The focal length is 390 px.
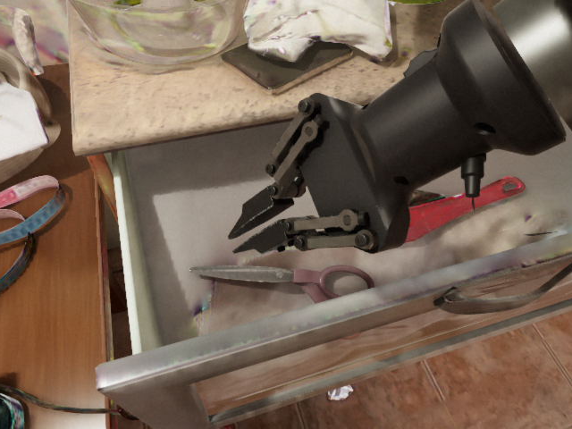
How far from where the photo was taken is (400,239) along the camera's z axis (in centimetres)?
20.5

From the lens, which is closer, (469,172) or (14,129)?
(469,172)

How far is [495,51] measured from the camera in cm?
13.6

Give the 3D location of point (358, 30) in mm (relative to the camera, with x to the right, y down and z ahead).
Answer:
(78, -198, 425)

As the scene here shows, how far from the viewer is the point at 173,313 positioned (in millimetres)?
389

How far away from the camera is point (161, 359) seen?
0.255 metres

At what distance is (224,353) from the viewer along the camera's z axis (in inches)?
10.30

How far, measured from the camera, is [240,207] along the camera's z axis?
0.456 meters

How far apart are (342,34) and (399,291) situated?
0.277 meters

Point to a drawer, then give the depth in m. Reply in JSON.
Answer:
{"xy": [462, 302], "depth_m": 0.308}

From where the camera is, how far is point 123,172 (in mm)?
410

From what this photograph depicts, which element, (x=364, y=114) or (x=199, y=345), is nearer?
(x=364, y=114)

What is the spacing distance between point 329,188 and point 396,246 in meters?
0.046

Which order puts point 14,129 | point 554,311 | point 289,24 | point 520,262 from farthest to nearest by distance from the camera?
point 554,311 > point 14,129 > point 289,24 > point 520,262

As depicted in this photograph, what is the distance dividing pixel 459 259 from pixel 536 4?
415 mm

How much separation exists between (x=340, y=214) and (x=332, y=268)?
235 millimetres

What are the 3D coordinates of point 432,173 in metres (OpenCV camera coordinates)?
(0.066, -0.018, 0.180)

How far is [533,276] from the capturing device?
1.188 ft

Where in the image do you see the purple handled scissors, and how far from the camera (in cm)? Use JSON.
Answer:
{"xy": [307, 284], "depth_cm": 42.0}
